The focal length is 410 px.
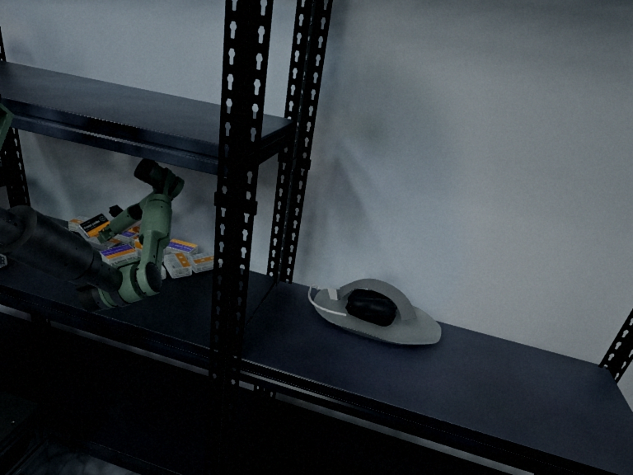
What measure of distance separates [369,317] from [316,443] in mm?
512

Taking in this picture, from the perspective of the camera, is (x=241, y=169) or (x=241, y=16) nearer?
(x=241, y=16)

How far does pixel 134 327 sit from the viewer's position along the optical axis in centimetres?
94.3

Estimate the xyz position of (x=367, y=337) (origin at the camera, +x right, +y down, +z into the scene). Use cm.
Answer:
(12.7, 25.2, 103.0)

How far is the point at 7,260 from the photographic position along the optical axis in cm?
109.4

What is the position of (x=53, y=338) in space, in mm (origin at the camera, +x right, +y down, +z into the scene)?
(-966, 371, 1508)

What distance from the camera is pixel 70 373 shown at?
1.38 m

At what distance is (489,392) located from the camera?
3.020 ft

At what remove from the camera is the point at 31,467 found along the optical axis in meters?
1.18

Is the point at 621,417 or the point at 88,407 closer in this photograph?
the point at 621,417

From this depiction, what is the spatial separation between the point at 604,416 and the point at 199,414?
1.10 metres

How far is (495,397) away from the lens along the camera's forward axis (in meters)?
0.91

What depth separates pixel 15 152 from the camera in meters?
1.27

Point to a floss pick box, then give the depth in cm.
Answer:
(178,266), 113.5 cm

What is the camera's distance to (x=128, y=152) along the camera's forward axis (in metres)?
0.76

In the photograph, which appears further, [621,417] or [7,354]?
[7,354]

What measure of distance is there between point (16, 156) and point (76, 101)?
620 mm

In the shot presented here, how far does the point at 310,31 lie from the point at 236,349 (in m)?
0.71
